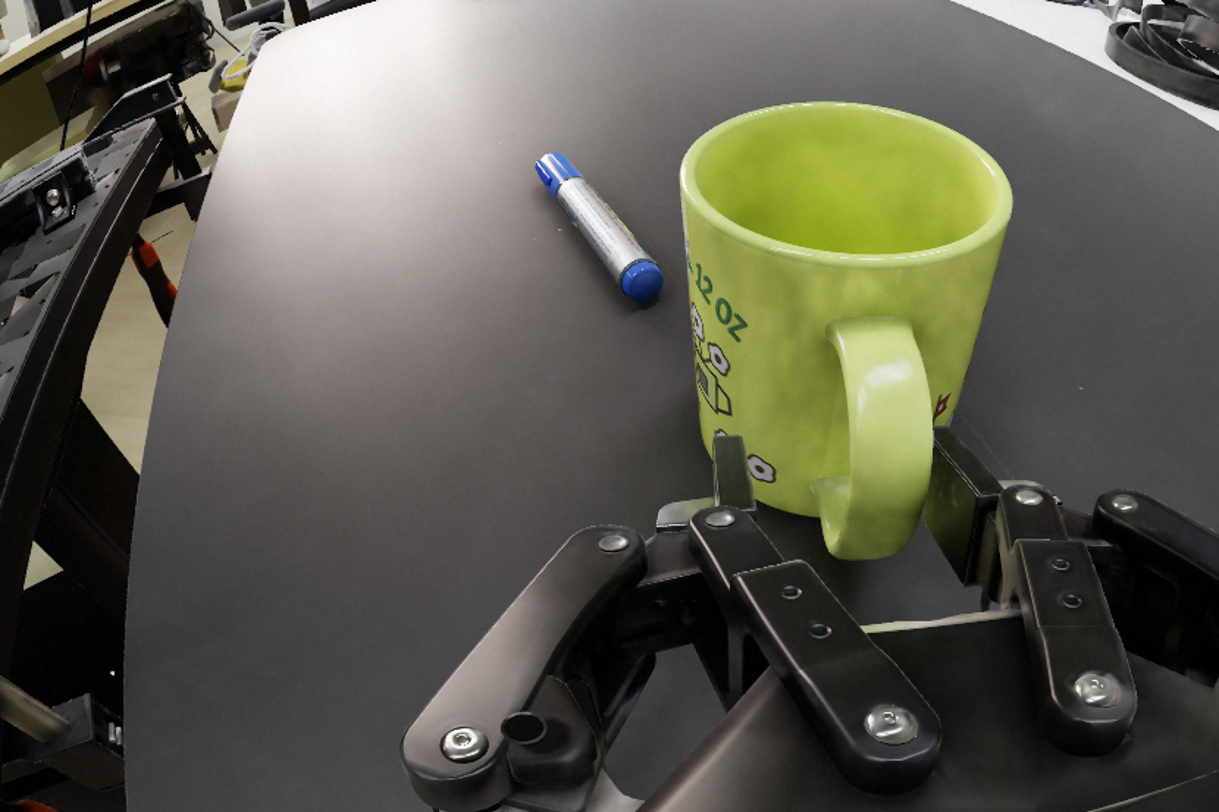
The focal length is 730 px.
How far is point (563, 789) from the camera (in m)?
0.076
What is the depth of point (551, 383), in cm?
26.5
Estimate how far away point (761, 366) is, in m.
0.179
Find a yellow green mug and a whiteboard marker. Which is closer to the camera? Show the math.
Yellow green mug: pixel (846, 220), depth ≈ 23.2 cm
Whiteboard marker: pixel (579, 197), depth ≈ 32.7 cm
Depths: 23.2 < 32.7
Closer to the camera: yellow green mug
